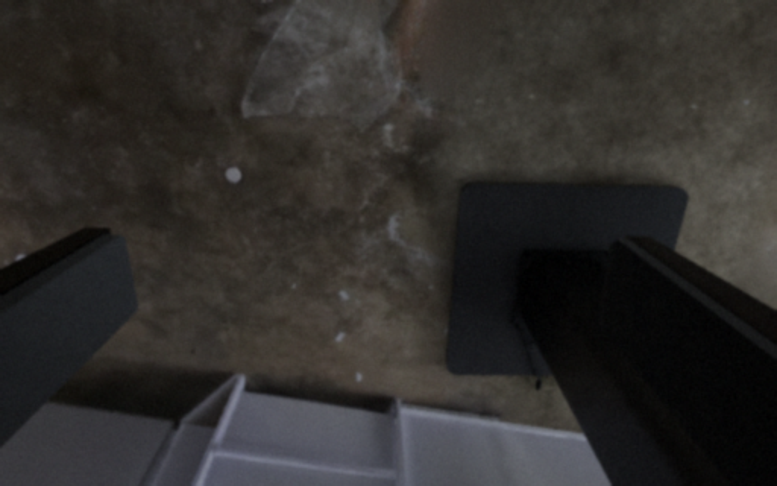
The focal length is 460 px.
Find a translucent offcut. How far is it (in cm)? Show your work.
Pixel: (317, 44)
Edge pixels: (257, 63), (393, 63)
Size in the image = 393 − 257 = 136 px
Physical size ≈ 26.2 cm
Distance = focal length × physical size / size in the image = 460 × 26.2 / 136 = 88.6 cm
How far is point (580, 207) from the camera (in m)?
0.985
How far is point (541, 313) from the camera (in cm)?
94.3
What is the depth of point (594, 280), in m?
0.924
